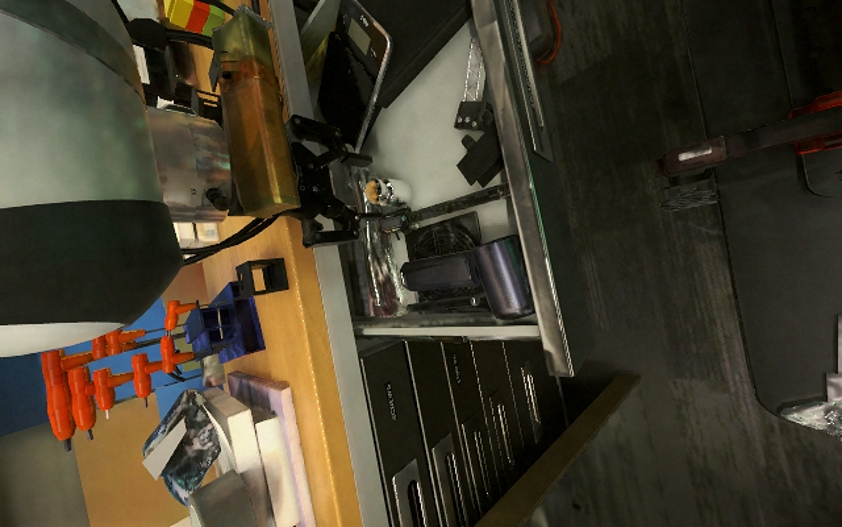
need width of the black block @ column 276, row 266
Report lengths in mm. Leave out the unit. -> 45
Find the distance between the drawer @ column 467, row 390 and the camera. Report lengths in mm. Leave out the unit. -> 583
Give me the longest visible dimension of the black block @ column 276, row 266. Report lengths in mm. Leave out the unit. -> 68
What's the camera depth reading for the black block @ column 276, row 266 (mm)? Leave out the unit. -> 403
